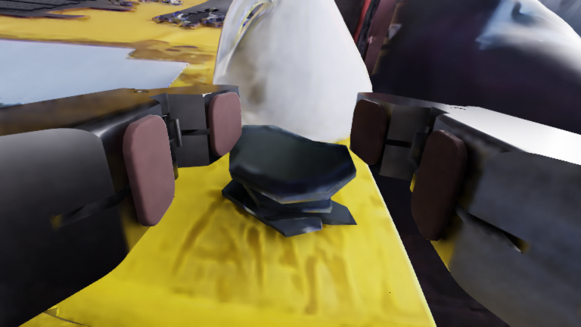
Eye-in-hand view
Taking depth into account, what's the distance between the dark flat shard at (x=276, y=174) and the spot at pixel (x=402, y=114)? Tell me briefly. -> roughly 64 mm
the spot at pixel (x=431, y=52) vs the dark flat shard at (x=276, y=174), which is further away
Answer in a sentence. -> I think the spot at pixel (x=431, y=52).
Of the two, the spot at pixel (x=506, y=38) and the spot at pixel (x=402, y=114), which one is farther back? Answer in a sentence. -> That would be the spot at pixel (x=506, y=38).
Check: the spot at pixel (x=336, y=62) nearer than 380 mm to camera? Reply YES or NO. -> YES
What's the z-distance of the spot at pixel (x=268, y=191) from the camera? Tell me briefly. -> Approximately 119 mm.
